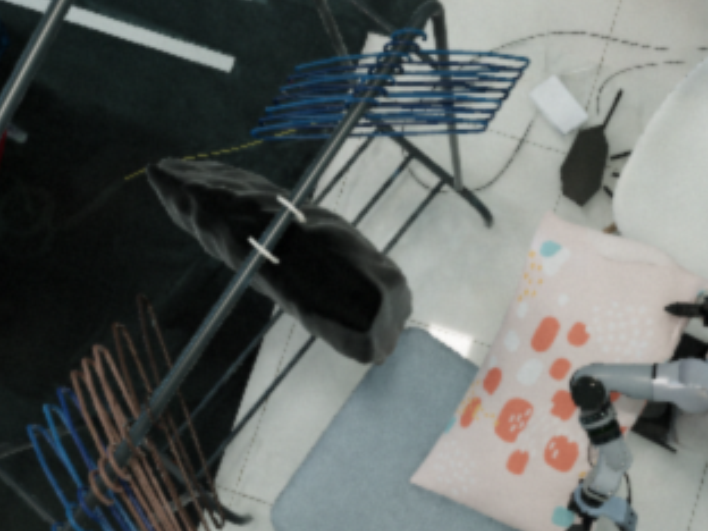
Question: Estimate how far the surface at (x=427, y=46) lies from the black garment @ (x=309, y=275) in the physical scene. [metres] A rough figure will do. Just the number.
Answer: 1.4

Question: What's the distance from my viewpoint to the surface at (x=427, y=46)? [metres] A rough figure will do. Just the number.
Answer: 2.6

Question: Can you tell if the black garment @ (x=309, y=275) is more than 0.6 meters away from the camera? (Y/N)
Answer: Y

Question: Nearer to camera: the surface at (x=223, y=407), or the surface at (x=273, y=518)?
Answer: surface at (x=273, y=518)

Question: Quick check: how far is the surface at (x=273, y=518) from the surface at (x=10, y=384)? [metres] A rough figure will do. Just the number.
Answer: 1.0

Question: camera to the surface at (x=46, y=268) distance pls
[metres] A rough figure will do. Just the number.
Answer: 2.6

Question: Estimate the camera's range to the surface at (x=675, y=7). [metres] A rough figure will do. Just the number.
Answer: 2.5

